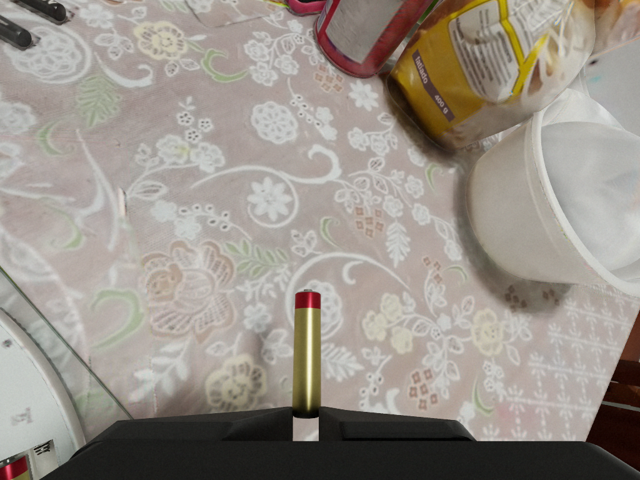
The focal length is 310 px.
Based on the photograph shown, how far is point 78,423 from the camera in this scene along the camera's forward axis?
149 mm

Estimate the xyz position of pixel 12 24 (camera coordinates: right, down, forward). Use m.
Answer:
(-0.179, -0.125, 0.181)

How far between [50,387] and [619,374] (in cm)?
70.1

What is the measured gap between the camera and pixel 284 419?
0.087 metres

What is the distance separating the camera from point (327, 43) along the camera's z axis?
27.9 cm

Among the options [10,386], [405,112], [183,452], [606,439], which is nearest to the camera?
[183,452]

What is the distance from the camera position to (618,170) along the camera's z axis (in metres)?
0.231

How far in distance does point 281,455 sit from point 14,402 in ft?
0.544

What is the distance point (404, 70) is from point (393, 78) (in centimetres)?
2.1

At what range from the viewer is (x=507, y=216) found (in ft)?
0.845

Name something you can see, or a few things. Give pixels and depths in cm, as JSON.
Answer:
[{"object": "gold battery", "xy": [305, 339], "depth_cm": 11.3}]

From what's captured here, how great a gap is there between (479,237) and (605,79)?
0.303 meters

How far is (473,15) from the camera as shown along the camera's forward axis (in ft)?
0.693

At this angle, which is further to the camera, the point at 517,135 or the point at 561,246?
the point at 517,135

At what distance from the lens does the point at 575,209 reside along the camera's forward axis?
23.1cm

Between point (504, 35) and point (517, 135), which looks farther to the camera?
point (517, 135)

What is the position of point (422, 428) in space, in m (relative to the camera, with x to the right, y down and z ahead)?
(0.014, 0.026, 0.043)

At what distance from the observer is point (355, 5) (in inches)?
9.55
